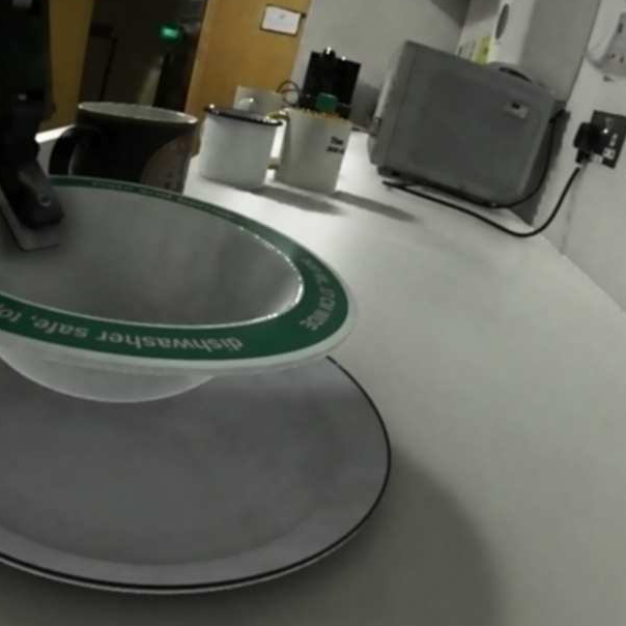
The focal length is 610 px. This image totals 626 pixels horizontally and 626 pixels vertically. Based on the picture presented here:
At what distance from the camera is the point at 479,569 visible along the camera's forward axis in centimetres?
20.6

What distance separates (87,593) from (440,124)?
3.419 feet

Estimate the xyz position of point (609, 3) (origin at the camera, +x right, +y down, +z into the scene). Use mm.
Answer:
(526, -570, 924)

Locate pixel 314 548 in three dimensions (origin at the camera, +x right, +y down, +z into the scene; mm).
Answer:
(1, 68, 170)

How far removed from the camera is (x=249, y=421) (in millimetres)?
246

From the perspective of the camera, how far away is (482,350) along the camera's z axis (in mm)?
415

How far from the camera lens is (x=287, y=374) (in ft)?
0.93

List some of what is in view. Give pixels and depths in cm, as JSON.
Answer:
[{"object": "white bowl", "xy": [92, 297], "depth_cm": 24.6}, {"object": "white mug", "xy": [240, 152], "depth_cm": 66.4}, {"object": "grey microwave oven", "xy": [460, 97], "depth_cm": 103.8}]

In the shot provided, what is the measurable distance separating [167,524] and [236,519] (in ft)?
0.08

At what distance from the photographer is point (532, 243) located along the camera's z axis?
0.94 metres

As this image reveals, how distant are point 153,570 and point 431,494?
129 mm

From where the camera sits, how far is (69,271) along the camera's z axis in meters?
0.24

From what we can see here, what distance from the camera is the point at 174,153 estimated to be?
0.42 metres

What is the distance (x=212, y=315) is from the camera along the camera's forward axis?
0.24 meters
